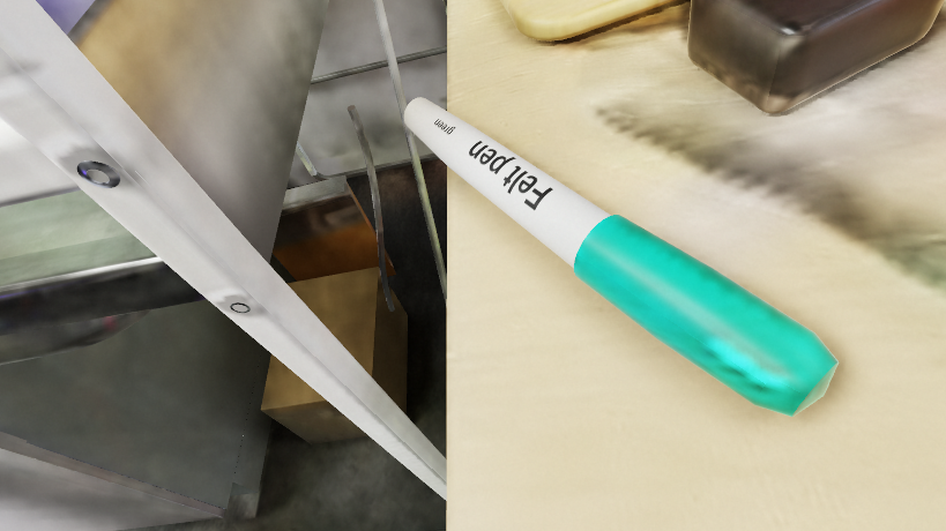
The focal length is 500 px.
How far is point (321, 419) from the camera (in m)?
0.997
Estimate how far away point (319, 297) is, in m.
1.071
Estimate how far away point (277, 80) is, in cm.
23.0
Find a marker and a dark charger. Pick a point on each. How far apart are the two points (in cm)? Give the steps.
Marker: pixel (488, 163), depth ≈ 13.7 cm
Dark charger: pixel (825, 34), depth ≈ 12.5 cm
Offset in the image plane ≈ 8.9 cm
Depth offset = 13.7 − 12.5 = 1.2 cm
Distance = √(offset in the image plane² + depth offset²) = √(8.9² + 1.2²) = 9.0 cm
